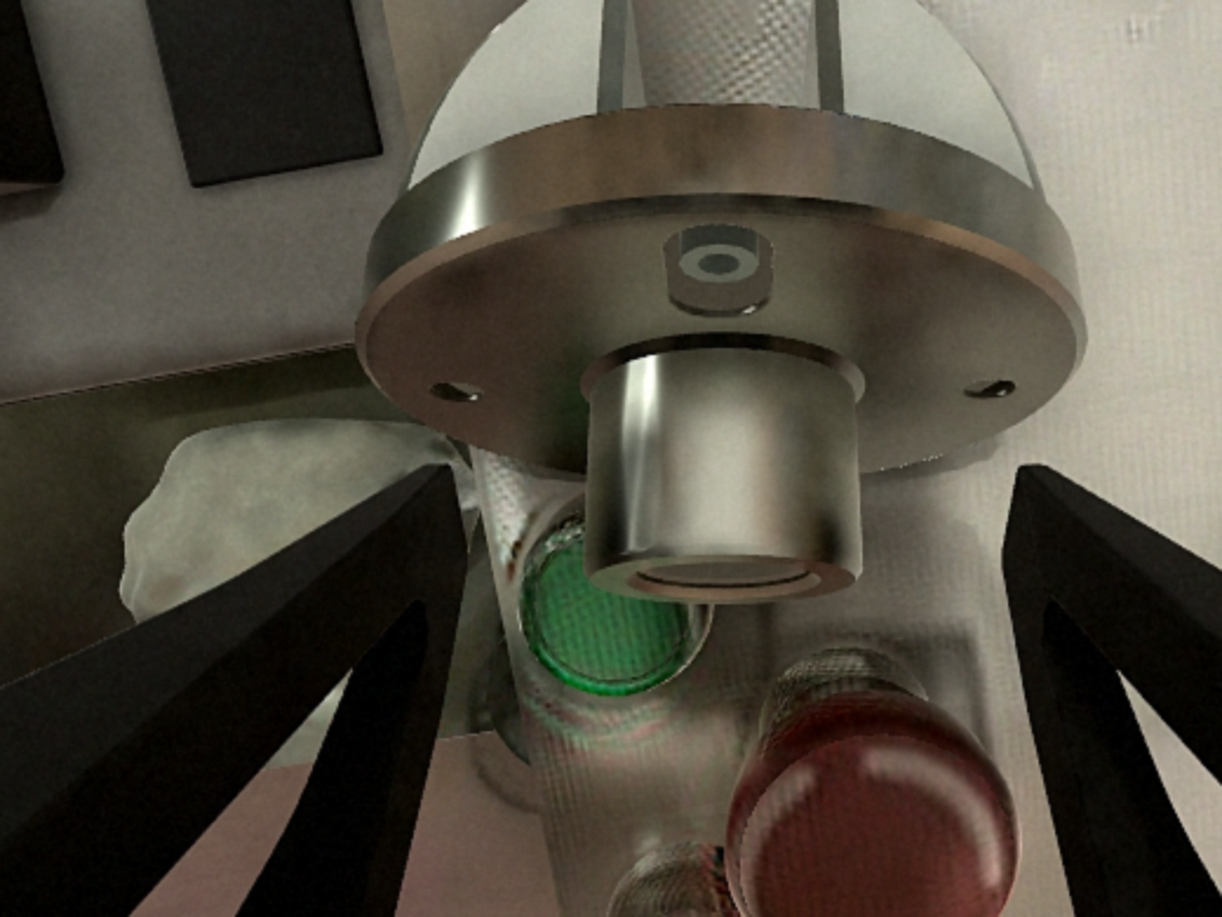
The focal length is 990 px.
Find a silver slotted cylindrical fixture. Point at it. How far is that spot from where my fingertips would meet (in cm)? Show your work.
Where the fingertips would meet: pixel (734, 509), depth ~ 10.9 cm
Silver slotted cylindrical fixture: pixel (823, 252), depth ~ 8.5 cm
Forward = object depth - fingertip depth = 8.5 - 10.9 = -2.4 cm
Right of the fingertips ~ 0.8 cm
Down from the fingertips ~ -2.6 cm
Distance = sqrt(forward**2 + right**2 + down**2) = sqrt((-2.4)**2 + 0.8**2 + (-2.6)**2) = 3.6 cm
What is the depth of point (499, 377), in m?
0.11
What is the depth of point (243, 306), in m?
0.77
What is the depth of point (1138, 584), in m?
0.07
